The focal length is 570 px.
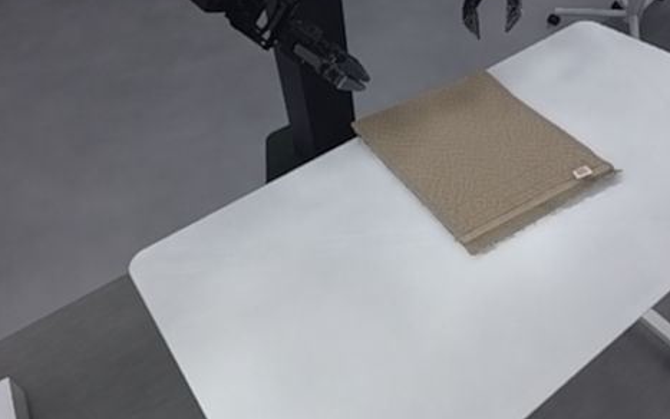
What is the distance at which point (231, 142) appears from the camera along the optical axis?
8.000 feet

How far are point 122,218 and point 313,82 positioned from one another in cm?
106.9

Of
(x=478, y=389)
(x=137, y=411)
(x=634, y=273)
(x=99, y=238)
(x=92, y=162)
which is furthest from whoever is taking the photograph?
(x=92, y=162)

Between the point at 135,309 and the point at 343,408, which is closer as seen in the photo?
the point at 343,408

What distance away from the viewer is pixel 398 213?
39.24 inches

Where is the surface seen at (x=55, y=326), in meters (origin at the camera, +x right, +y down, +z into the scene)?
(-0.888, 0.370, 1.884)

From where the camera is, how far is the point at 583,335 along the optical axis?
0.794 meters

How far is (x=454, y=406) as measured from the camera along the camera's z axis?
74.9cm

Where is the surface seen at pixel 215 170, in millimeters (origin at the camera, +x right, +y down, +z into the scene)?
(-479, -161, 2327)

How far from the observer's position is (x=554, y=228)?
3.052 feet

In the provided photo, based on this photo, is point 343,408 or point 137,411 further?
point 137,411

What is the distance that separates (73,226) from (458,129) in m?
1.636

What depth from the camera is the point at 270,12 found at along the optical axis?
147.0cm

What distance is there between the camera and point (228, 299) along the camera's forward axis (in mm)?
913

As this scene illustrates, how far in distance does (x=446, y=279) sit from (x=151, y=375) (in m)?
1.162

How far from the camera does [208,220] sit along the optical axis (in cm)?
104.0

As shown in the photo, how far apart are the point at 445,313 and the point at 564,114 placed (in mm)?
541
